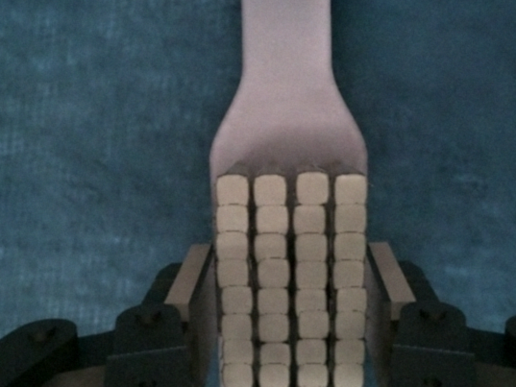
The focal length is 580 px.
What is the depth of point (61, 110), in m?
0.164
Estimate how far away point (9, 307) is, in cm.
17.7
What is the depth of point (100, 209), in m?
0.170
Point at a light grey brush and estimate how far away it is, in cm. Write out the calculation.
Pixel: (267, 156)
Edge pixels: (209, 159), (367, 161)
Apparent size = √((367 − 209)² + (161 − 159)²) = 158 px
Actual size ≈ 3.7 cm
Distance from the camera = focal length × actual size / apparent size = 580 × 3.7 / 158 = 13.6 cm
